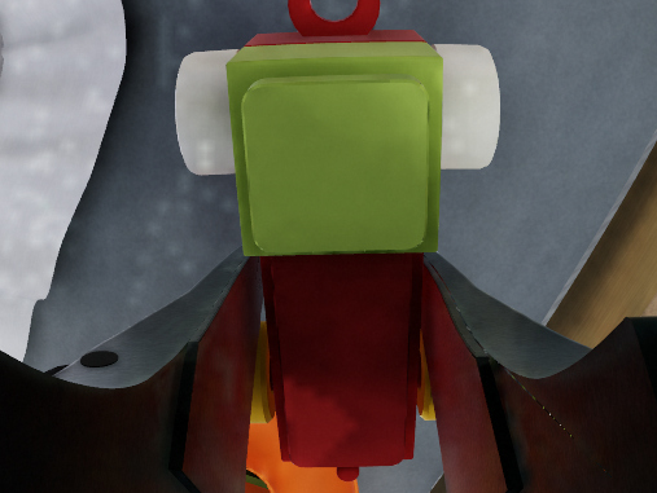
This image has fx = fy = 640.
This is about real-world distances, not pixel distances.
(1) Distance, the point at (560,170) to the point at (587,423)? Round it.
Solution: About 16 cm.
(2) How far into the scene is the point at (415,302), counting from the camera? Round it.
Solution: About 13 cm.
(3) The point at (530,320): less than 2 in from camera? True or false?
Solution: False.
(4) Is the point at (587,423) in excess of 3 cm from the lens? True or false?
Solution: True.
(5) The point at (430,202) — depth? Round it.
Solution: About 10 cm.
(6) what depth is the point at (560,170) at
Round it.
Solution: About 18 cm.
